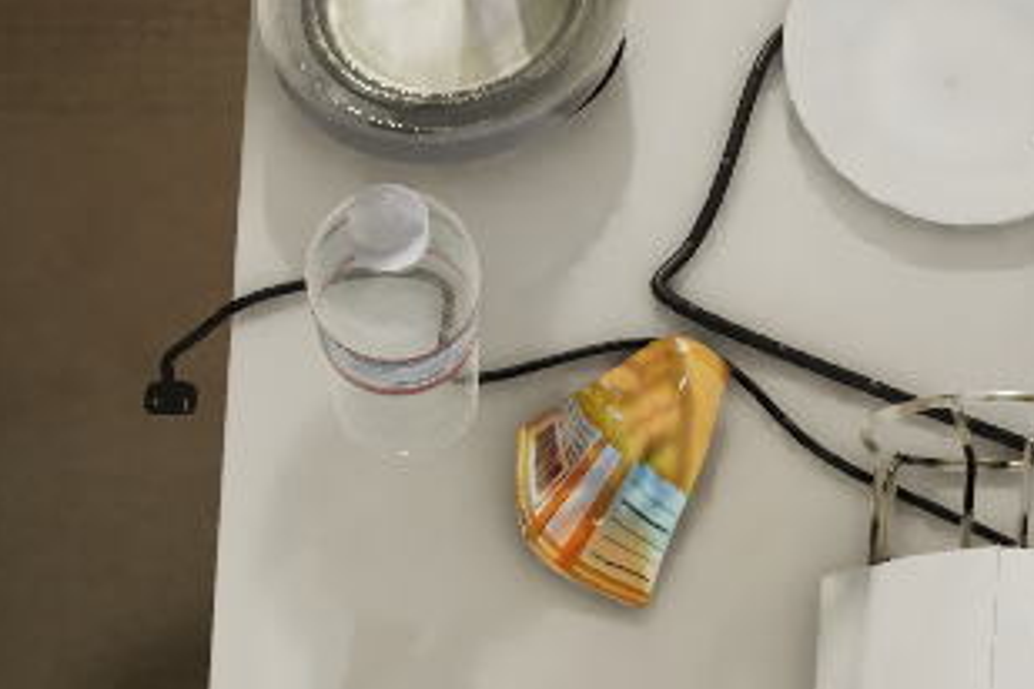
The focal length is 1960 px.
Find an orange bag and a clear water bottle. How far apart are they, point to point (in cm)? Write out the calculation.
Orange bag: pixel (593, 510), depth ≈ 85.1 cm
Clear water bottle: pixel (416, 386), depth ≈ 76.4 cm
Gap across the image ≈ 8.1 cm
Depth gap = 85.1 - 76.4 = 8.7 cm
Total distance = sqrt(gap across the image^2 + depth gap^2) = sqrt(8.1^2 + 8.7^2) = 11.9 cm
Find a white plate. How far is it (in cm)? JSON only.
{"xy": [945, 45], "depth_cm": 96.7}
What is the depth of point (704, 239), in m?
0.917
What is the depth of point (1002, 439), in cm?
89.8
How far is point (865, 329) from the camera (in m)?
0.913
